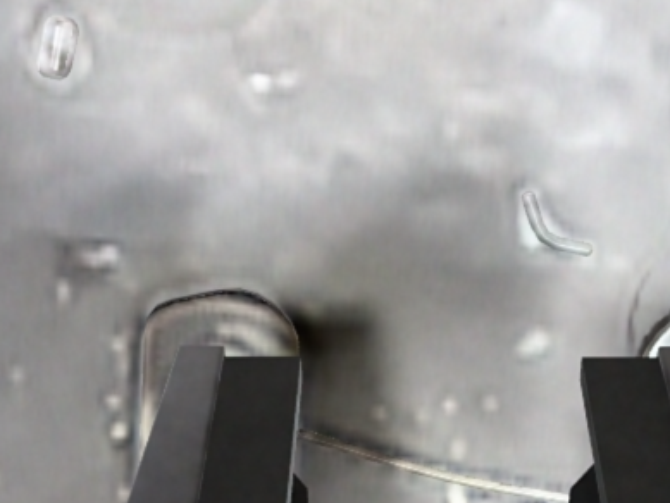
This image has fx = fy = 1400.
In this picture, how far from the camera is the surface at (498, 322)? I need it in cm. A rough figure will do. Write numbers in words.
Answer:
nineteen centimetres
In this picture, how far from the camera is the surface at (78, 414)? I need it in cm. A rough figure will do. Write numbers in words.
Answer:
nineteen centimetres
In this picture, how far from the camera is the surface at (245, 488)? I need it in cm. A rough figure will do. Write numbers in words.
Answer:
twelve centimetres
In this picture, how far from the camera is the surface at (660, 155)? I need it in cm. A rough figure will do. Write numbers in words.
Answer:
nineteen centimetres
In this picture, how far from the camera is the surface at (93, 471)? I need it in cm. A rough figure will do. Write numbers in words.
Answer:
nineteen centimetres
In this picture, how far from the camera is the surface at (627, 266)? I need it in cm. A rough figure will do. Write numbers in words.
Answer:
nineteen centimetres
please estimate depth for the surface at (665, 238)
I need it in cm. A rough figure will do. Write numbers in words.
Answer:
nineteen centimetres
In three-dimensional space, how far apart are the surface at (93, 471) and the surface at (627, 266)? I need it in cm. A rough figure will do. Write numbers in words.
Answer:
eight centimetres
